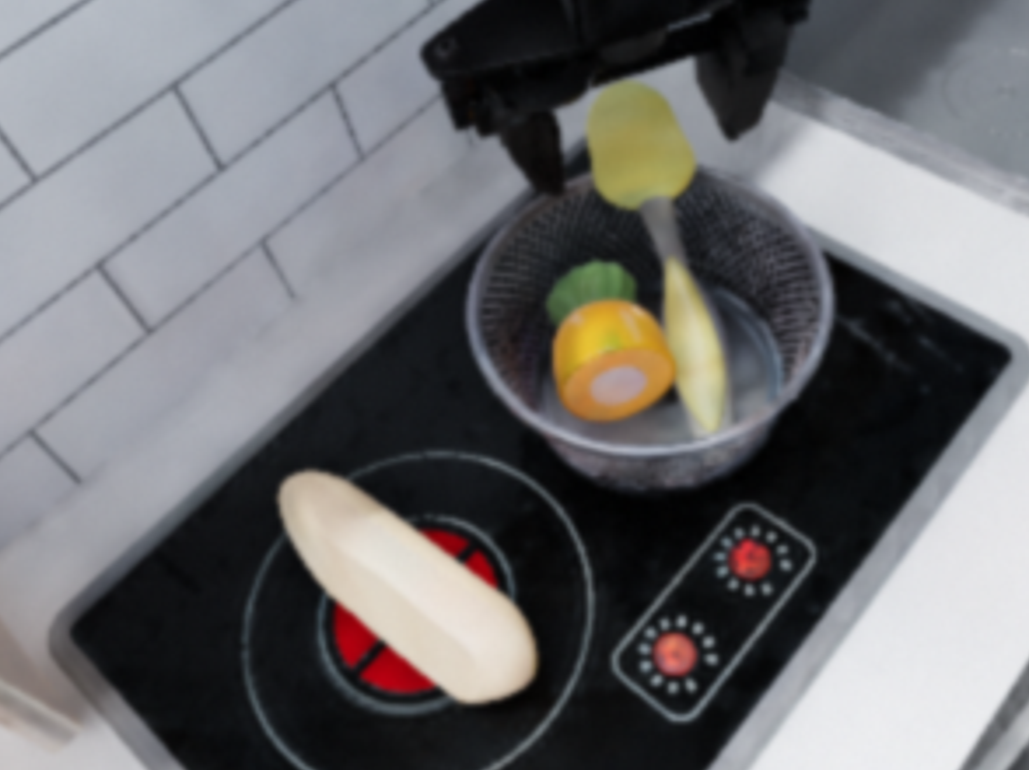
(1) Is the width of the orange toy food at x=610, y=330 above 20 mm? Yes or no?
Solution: Yes
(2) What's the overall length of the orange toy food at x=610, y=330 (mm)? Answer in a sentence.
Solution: I'd guess 52 mm.
